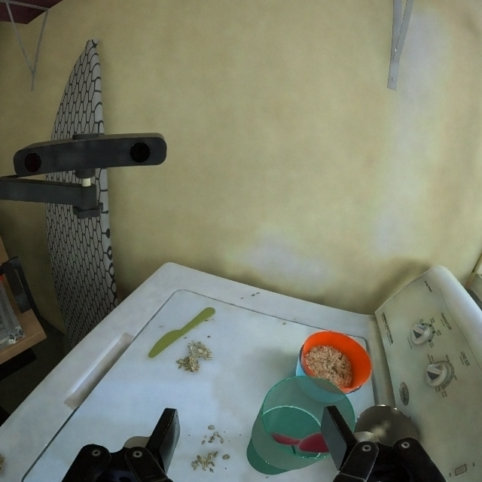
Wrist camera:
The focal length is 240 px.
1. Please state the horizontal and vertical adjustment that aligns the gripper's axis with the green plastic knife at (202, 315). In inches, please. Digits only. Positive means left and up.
3.1, -1.1
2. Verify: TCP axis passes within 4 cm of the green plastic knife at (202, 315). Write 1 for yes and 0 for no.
0
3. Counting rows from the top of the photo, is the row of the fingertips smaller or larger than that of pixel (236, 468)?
smaller
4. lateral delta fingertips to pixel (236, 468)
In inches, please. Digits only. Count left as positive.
0.4
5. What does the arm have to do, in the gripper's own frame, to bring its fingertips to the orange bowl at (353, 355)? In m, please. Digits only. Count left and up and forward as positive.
-0.187, -0.082, 0.229
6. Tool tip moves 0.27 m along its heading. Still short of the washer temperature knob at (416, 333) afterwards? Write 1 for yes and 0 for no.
0
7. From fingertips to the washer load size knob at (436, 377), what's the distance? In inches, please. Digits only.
12.8
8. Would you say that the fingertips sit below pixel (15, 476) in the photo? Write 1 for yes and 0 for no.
0
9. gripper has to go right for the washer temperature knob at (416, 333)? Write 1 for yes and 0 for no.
1
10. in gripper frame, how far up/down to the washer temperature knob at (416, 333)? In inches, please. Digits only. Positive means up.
-2.1
